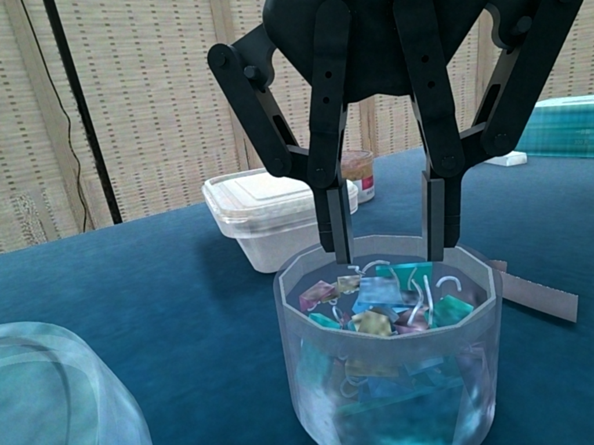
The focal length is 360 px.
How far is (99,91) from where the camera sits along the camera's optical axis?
0.912m

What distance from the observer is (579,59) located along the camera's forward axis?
3.926ft

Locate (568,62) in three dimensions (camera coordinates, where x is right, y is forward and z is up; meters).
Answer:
(0.916, 1.214, 0.540)

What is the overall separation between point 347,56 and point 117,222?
2.378 feet

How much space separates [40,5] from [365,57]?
1.010 meters

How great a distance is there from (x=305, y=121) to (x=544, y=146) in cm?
76.0

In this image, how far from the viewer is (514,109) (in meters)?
0.129

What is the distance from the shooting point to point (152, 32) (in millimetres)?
947

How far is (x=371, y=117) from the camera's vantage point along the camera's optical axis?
4.352ft

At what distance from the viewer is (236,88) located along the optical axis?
14.8 cm

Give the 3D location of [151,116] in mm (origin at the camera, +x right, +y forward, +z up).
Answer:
(-400, 987, 290)

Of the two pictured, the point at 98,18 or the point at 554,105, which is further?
the point at 98,18

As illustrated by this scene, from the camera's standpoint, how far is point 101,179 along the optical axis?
2.336ft

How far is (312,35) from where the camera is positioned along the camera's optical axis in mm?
136

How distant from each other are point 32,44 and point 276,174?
96.7 cm

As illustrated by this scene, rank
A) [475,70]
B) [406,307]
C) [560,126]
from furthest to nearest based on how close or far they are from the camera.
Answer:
[475,70], [560,126], [406,307]

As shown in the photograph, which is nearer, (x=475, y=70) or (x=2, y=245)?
(x=2, y=245)
